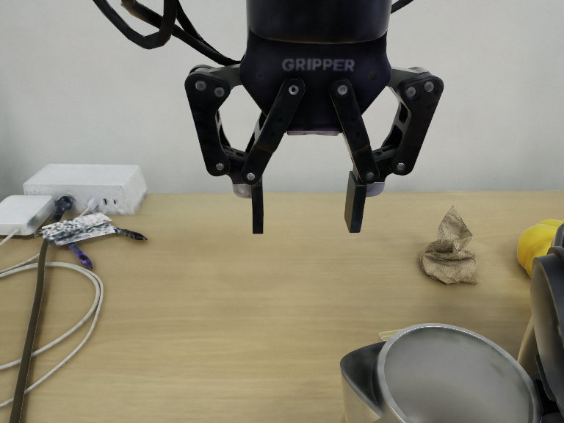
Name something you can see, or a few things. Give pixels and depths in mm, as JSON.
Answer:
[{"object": "thin white cable", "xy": [63, 362], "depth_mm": 438}, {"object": "dark cable", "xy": [71, 226], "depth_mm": 620}, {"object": "crumpled brown napkin", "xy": [455, 261], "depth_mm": 565}, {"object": "white charging cable", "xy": [78, 324], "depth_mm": 482}, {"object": "white power strip box", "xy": [108, 183], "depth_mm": 672}, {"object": "purple pen", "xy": [73, 245], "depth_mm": 606}]

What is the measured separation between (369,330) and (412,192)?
36.2cm

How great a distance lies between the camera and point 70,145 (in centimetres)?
81.4

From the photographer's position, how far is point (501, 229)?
658 millimetres

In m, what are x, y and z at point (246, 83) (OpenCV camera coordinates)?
(-0.019, -0.068, 0.218)

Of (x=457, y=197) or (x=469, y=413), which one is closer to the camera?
(x=469, y=413)

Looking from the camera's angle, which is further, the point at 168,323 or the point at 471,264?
the point at 471,264

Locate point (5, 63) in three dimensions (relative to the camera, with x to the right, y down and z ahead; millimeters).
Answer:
(-494, -265, 732)

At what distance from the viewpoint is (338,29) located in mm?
183

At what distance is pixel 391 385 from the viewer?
1.009 ft

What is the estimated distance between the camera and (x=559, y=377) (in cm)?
16.2

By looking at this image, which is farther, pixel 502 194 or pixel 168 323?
pixel 502 194

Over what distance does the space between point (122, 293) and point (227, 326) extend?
0.507 ft

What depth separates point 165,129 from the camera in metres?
0.80

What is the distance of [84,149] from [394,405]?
79.7cm

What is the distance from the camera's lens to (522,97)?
0.78 meters

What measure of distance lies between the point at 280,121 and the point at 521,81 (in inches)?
28.63

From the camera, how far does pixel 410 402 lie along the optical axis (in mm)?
326
